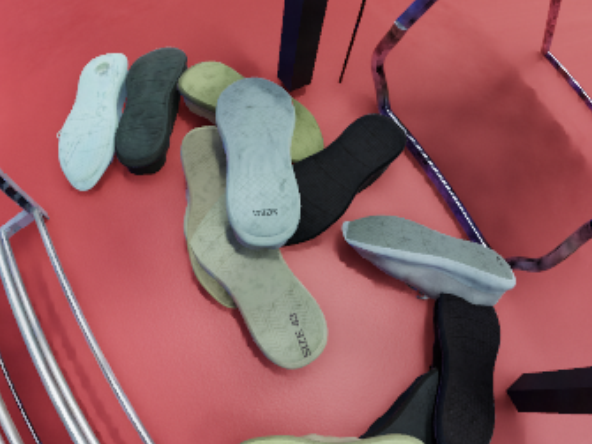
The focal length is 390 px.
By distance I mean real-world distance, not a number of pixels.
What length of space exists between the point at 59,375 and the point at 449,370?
49.5 centimetres

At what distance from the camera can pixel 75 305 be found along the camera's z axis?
448 mm

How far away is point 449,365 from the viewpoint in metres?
0.43

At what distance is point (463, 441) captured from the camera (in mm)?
378

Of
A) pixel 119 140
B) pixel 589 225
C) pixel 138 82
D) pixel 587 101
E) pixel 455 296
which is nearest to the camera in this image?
pixel 589 225

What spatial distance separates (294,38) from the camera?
21.26 inches

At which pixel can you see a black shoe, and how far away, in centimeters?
(469, 395), 41.2 centimeters

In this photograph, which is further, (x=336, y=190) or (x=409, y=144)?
(x=409, y=144)

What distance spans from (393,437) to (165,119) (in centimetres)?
52.9

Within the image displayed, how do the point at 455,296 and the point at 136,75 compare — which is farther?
the point at 136,75

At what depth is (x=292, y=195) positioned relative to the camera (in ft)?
1.52

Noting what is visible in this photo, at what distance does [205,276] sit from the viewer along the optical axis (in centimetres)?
48.3

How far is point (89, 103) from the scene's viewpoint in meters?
0.56

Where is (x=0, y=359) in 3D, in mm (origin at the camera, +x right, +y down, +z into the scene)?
(-405, 165, 404)

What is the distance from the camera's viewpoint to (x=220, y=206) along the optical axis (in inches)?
20.19

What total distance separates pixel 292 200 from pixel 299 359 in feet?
0.62

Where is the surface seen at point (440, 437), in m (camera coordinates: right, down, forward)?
(0.170, 0.244, 0.383)

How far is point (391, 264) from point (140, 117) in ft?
1.38
